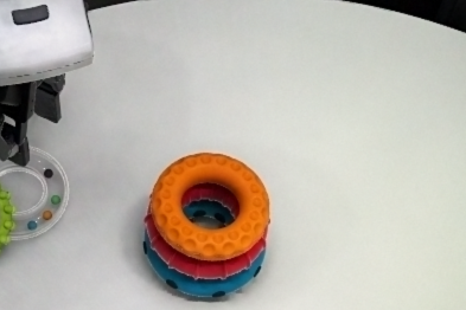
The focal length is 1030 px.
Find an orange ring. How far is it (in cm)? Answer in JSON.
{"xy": [184, 174], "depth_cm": 77.4}
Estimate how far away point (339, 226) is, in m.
0.84
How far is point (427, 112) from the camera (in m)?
0.91
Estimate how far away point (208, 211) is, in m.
0.82
